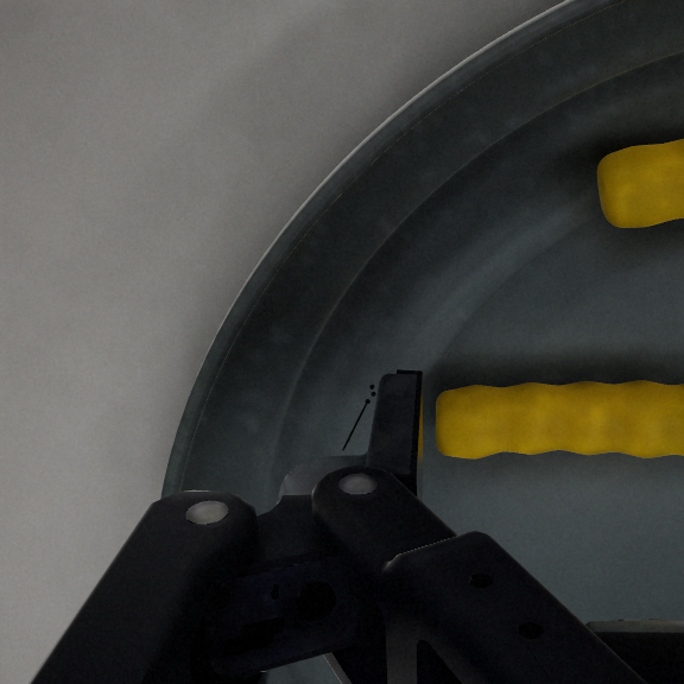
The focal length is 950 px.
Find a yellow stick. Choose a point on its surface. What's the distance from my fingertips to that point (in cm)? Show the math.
Where the fingertips would meet: pixel (605, 405), depth ≈ 17.4 cm
Yellow stick: pixel (632, 409), depth ≈ 18.1 cm
Ahead = object depth - fingertip depth = 18.1 - 17.4 = 0.7 cm
Right of the fingertips ≈ 0.6 cm
Down from the fingertips ≈ 0.1 cm
Total distance = √(ahead² + right² + down²) = √(0.7² + 0.6² + 0.1²) = 0.9 cm
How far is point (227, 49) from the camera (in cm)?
17.3
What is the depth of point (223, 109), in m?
0.18
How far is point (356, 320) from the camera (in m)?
0.18
